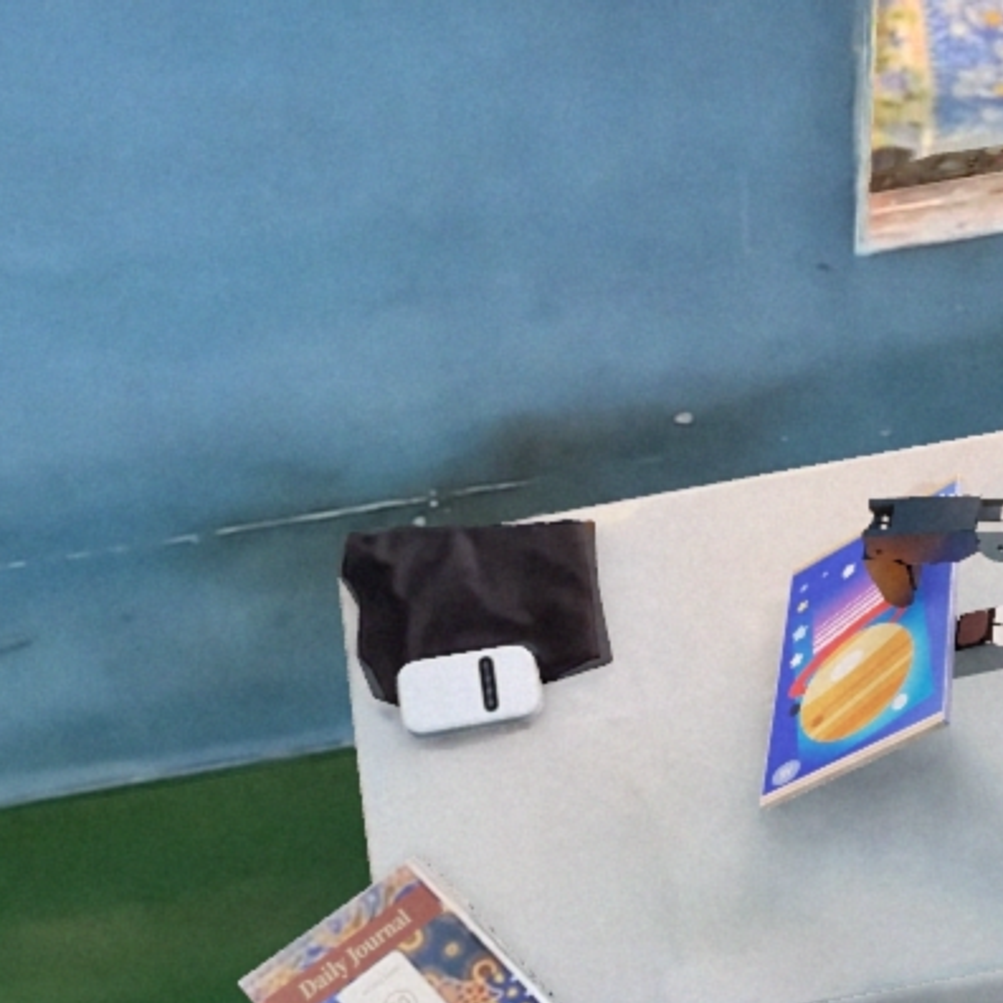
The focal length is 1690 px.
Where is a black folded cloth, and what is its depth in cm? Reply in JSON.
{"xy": [401, 591], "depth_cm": 135.9}
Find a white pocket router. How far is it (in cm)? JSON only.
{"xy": [505, 687], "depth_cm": 129.3}
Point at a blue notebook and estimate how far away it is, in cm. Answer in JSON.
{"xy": [867, 700], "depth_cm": 114.8}
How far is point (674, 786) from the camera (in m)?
1.248
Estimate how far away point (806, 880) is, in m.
1.195
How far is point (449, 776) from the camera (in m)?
1.268
